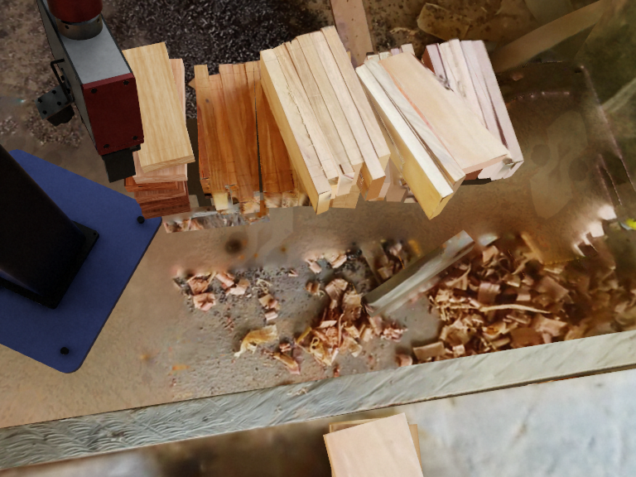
Compared with the pale wooden block at (325, 165), is point (101, 216) closer to the camera?
(A) Yes (B) No
B

Say the depth of point (127, 55).
(A) 0.171 meters (B) 0.297 meters (C) 0.894 meters (D) 0.515 meters
C

Please report the distance between the lens and point (359, 421).
(A) 0.948 meters (B) 2.237 meters (C) 0.617 meters (D) 1.456 meters
C

What's the depth of point (92, 195) in this frame?
(A) 2.934 meters (B) 2.041 meters (C) 4.217 meters (D) 1.420 meters
D

Which of the orange-brown wooden block at (248, 143) and point (84, 204) is the camera farther from?
(A) point (84, 204) (B) the orange-brown wooden block at (248, 143)
A

What is the depth value of point (503, 130)?
(A) 0.691 meters (B) 1.387 meters (C) 0.979 meters (D) 0.488 meters
C

For the log: distance between point (92, 195) and the pale wooden block at (325, 165)?
(A) 1.665 meters (B) 0.795 meters (C) 7.297 meters (D) 3.485 meters
B

How far from the camera would you say point (411, 121) is?
(A) 0.875 meters (B) 1.330 meters
A

